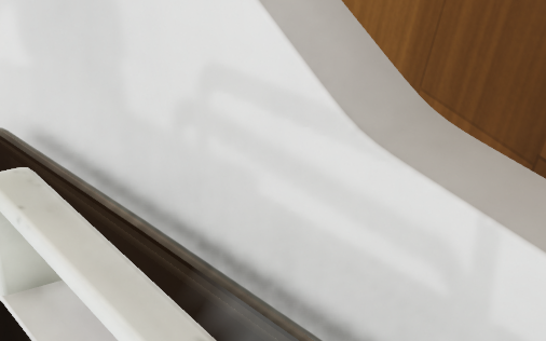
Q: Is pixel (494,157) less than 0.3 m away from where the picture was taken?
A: Yep.
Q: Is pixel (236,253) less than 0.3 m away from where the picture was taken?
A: Yep.
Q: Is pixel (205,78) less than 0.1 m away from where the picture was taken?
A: Nope.
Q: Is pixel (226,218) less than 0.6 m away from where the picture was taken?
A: Yep.
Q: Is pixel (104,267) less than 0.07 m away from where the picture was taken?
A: Nope.
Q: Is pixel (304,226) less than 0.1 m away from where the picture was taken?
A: Nope.
